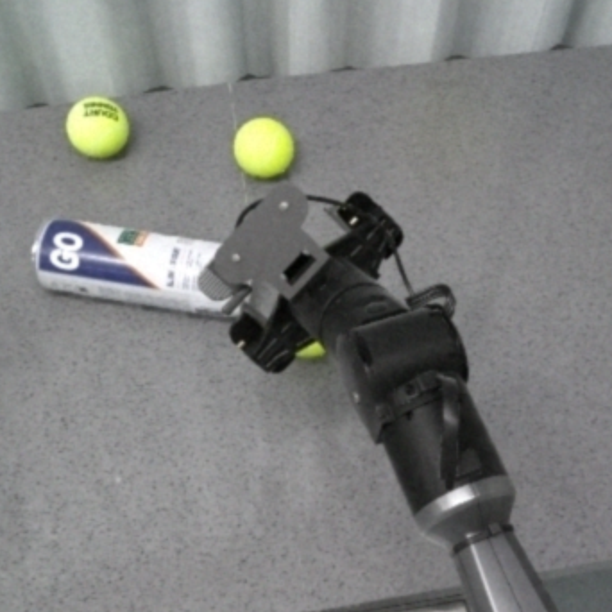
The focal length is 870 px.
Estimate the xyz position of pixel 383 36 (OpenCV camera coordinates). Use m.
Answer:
(0.098, -0.337, 1.092)

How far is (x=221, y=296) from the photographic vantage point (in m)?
0.565

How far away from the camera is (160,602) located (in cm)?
76.3

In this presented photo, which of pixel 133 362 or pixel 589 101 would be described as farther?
pixel 589 101

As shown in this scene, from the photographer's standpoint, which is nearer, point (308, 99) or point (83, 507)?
point (83, 507)

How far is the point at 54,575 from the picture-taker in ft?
2.549

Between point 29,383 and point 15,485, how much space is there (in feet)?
0.348

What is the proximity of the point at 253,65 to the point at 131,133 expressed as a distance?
7.24 inches

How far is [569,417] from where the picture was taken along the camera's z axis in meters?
0.856

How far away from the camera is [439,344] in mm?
477

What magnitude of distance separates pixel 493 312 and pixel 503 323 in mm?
17

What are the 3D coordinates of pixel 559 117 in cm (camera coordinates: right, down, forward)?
(31.8, -23.7, 107.7)

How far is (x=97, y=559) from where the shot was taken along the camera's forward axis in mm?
784

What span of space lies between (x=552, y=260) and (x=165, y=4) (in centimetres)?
52.5

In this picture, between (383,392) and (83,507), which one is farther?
(83,507)

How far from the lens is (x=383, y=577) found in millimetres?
773

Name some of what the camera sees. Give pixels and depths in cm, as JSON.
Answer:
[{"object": "yellow tennis ball", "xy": [265, 147], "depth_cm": 96.8}]

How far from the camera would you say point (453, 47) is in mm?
1146
